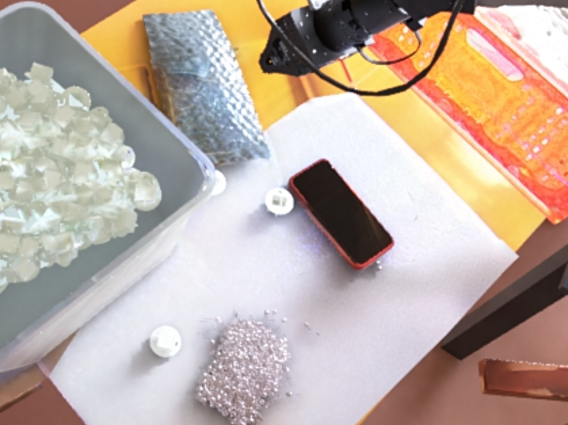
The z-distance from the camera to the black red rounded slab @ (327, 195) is 101.1 cm.
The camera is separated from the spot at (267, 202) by 98.6 cm.
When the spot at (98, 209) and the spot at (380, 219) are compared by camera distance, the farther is the spot at (380, 219).
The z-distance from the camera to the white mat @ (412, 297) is 100.1 cm.
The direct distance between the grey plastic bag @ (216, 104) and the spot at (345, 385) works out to 35.7 cm.
